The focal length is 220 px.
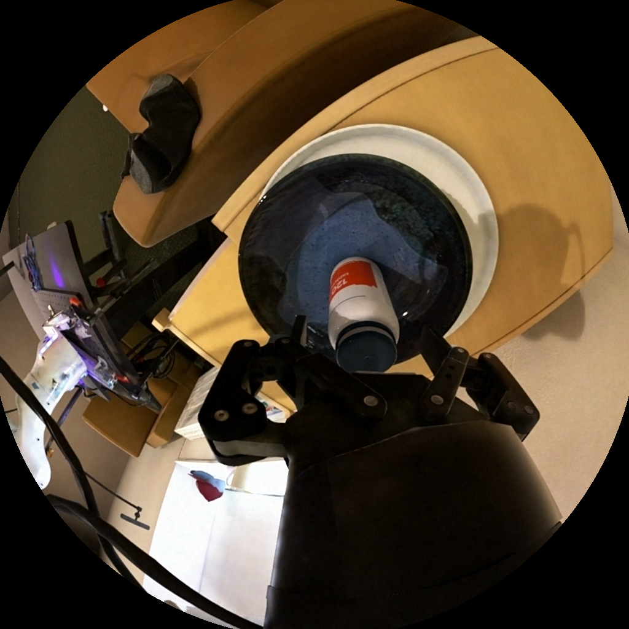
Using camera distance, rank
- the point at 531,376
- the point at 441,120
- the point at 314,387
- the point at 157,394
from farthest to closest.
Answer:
1. the point at 157,394
2. the point at 531,376
3. the point at 441,120
4. the point at 314,387

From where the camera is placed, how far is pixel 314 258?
21.0cm

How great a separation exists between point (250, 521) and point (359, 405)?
1362mm

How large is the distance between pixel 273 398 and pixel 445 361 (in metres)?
0.437

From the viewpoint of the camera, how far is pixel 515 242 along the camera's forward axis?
7.06 inches

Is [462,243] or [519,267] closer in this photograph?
[462,243]

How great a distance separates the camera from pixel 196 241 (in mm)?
857

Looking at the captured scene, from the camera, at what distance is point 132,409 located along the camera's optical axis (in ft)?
4.081

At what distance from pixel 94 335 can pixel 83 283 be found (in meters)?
0.147

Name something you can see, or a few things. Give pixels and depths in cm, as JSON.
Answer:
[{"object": "white pill bottle", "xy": [360, 315], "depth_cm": 13.7}, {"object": "dark grey socks", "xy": [153, 172], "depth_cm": 17.8}]

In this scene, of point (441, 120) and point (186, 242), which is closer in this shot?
point (441, 120)

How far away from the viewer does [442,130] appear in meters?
0.132

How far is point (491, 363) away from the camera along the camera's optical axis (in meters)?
0.094

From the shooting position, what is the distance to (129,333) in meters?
1.139

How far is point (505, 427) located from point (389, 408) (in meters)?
0.044

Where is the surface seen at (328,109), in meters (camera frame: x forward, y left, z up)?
(0.135, -0.012, 0.177)

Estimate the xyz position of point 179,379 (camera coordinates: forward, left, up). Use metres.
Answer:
(1.272, 0.905, -0.435)

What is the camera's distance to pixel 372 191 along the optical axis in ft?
0.506
